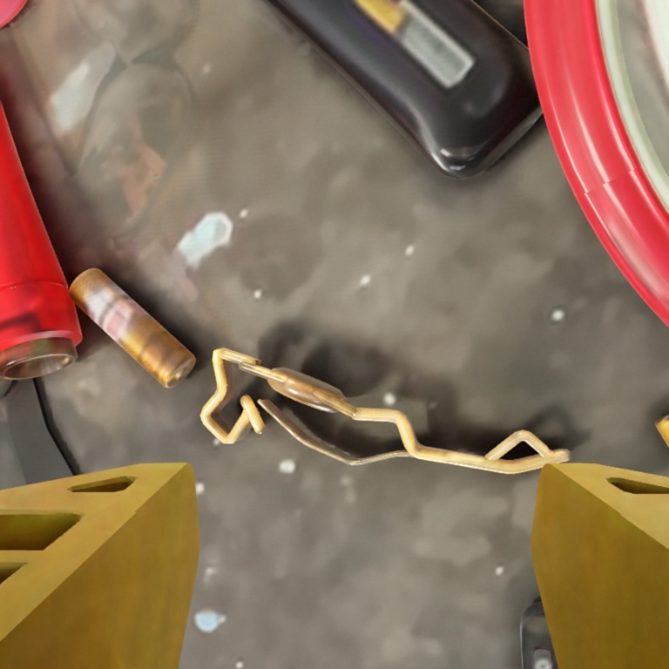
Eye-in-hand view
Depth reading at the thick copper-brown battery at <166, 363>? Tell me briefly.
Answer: Looks like 9.4 inches.
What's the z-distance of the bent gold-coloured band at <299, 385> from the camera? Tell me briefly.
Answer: Estimated at 8.5 inches.
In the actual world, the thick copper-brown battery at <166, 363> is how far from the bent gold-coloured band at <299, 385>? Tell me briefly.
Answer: About 1.9 inches, straight-line.
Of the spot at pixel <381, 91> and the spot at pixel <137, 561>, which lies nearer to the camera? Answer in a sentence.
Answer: The spot at pixel <137, 561> is nearer the lens.
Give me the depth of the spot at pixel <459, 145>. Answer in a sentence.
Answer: Its depth is about 8.6 inches.
